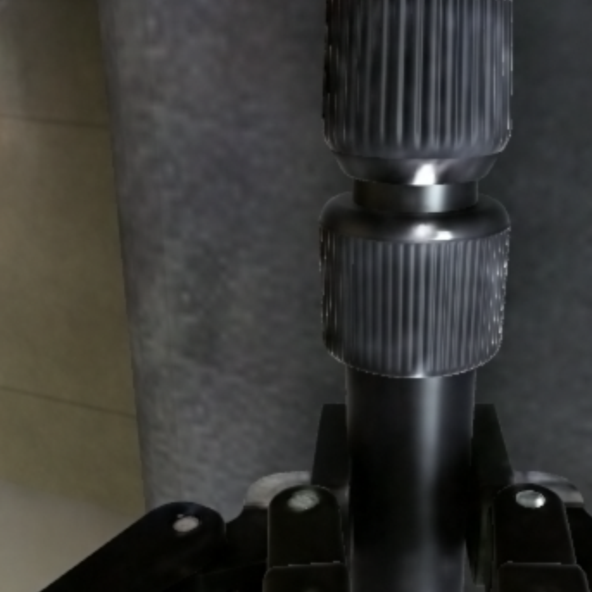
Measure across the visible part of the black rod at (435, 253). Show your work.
Actual size ≈ 3.1 cm
Edge pixels: (319, 252), (507, 254)
Apparent size = √((507 - 319)² + (254 - 252)²) = 188 px
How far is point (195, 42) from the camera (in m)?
0.17
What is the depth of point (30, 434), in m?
0.90
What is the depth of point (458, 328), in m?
0.12
